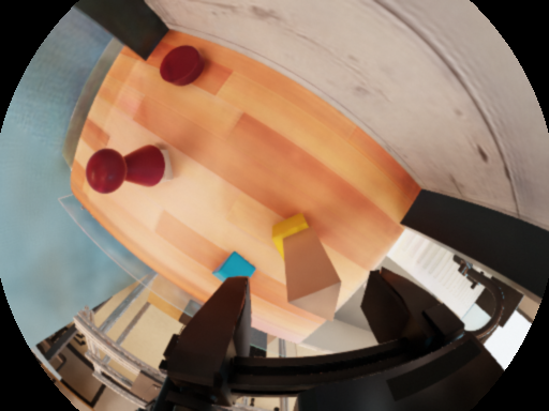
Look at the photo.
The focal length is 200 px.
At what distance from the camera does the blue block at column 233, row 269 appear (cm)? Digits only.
17.5
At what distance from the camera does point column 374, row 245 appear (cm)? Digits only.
18.3
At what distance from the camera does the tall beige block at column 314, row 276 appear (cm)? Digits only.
8.7
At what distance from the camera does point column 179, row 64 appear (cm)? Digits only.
12.8
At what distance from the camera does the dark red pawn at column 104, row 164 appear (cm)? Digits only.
8.5
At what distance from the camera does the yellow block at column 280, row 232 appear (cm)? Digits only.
15.0
